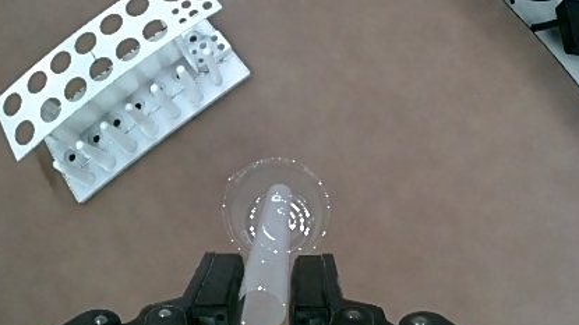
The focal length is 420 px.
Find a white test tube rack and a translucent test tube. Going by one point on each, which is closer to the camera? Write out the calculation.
White test tube rack: at (71, 126), depth ≈ 38.6 cm
Translucent test tube: at (265, 303), depth ≈ 15.9 cm
Comparison: 15.9 < 38.6
Closer to the camera: translucent test tube
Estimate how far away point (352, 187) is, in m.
0.405
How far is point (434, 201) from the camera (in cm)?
40.3
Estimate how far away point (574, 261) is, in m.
0.389
